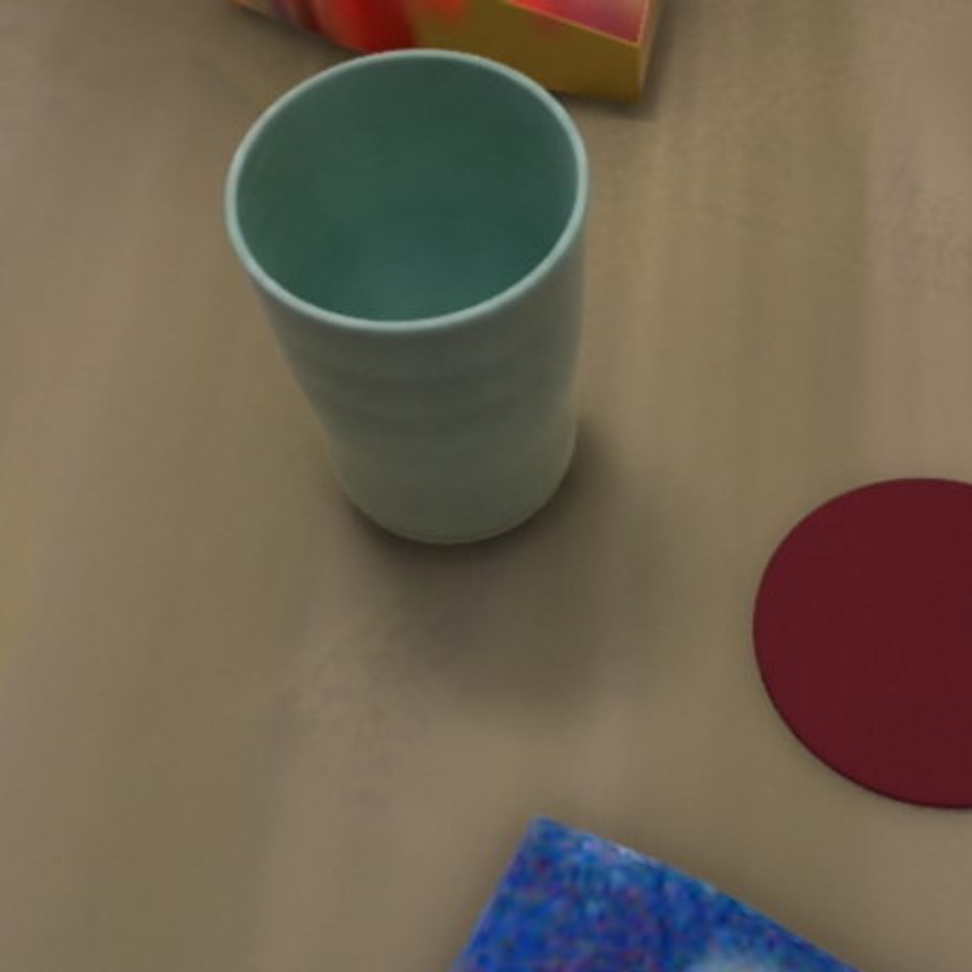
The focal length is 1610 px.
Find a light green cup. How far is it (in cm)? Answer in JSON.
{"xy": [432, 313], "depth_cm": 44.5}
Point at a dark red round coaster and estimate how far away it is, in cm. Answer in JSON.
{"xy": [926, 628], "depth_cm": 40.9}
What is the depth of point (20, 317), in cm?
47.9
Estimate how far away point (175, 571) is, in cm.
43.3
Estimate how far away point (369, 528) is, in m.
0.436
